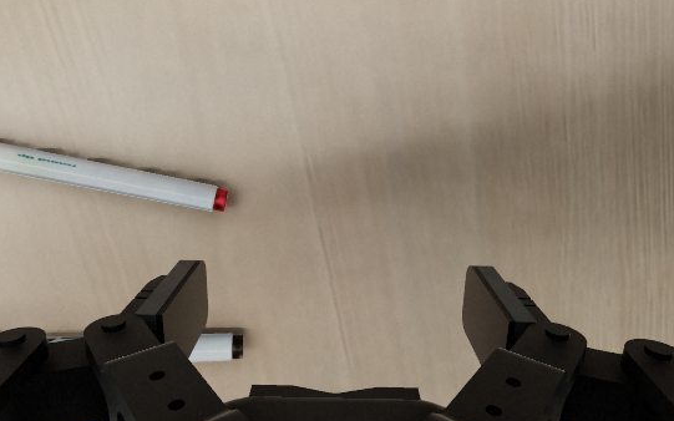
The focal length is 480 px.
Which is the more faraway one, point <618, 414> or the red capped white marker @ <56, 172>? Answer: The red capped white marker @ <56, 172>.
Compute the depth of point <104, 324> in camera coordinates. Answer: About 10.3 cm.
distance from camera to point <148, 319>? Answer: About 11.3 cm.
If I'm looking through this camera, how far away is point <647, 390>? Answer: About 9.2 cm.
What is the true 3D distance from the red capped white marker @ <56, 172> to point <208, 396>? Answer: About 19.7 cm.
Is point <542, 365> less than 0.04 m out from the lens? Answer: No.
